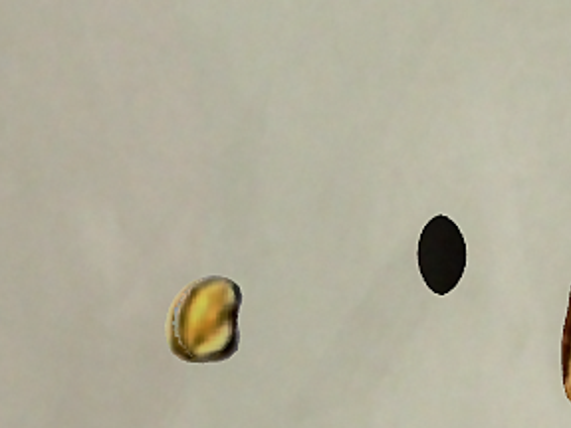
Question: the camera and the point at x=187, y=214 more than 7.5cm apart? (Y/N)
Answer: Y

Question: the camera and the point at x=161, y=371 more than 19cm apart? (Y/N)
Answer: N

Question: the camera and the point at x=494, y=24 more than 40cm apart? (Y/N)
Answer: N

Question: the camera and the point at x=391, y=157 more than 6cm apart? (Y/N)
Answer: Y

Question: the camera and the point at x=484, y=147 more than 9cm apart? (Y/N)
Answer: Y

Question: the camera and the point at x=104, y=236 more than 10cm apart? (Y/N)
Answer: Y

